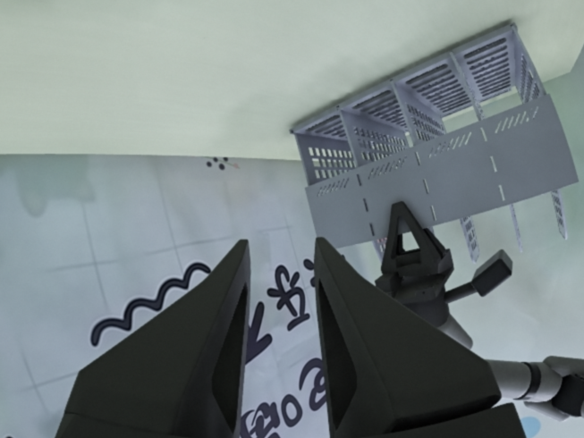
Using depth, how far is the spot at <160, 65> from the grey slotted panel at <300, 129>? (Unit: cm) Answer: That's roughly 24.1cm.
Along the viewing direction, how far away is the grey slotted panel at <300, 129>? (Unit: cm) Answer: 43.0cm or so.
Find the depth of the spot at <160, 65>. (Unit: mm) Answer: That's 219mm.
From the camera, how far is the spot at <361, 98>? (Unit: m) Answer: 0.367m.
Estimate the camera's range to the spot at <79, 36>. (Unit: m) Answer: Depth: 0.151m.
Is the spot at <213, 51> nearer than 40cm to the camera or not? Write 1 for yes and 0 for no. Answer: 1
